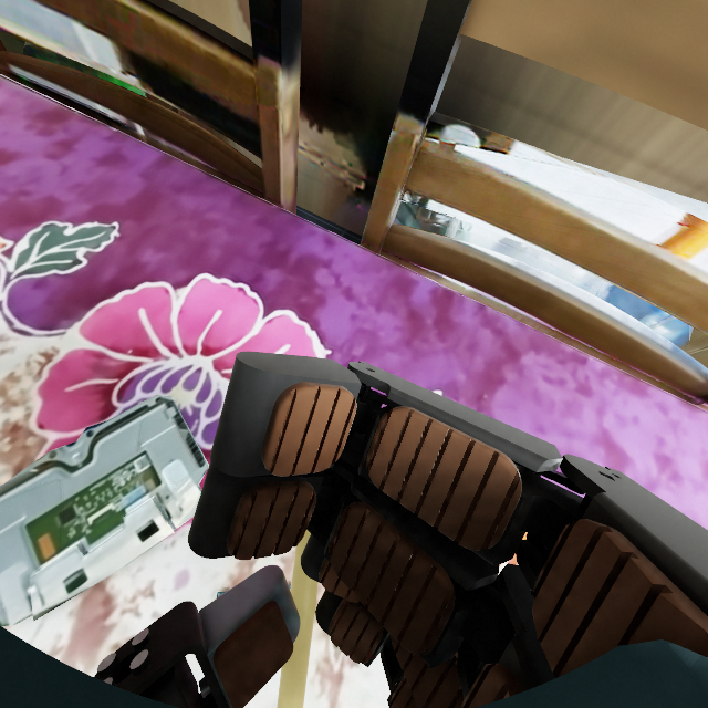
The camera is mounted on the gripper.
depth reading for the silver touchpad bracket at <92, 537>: 0.16 m
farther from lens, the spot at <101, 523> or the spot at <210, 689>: the spot at <101, 523>
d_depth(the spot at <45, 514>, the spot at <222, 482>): 0.10 m
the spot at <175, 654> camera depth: 0.07 m
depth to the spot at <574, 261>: 0.27 m
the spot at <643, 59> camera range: 0.16 m
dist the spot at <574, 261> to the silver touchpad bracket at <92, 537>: 0.43 m
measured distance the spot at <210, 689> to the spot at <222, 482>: 0.07 m
